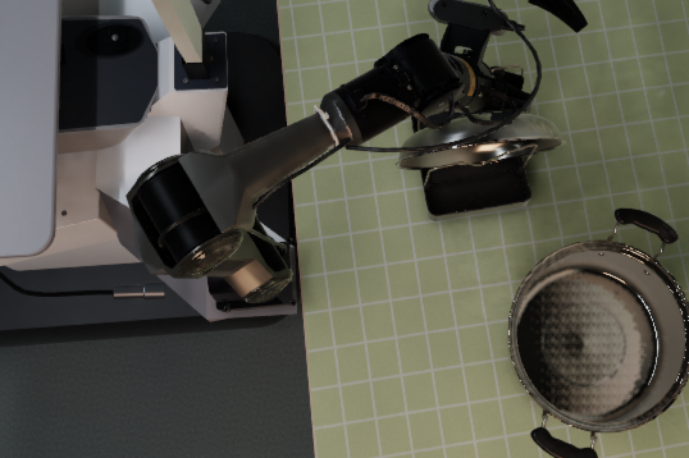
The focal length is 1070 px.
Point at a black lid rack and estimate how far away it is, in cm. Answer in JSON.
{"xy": [450, 187], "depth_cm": 143.7}
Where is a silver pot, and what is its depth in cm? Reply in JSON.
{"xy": [575, 321], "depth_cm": 139.9}
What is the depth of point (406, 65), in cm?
99.6
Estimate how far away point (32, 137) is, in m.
1.353
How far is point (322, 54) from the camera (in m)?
1.482
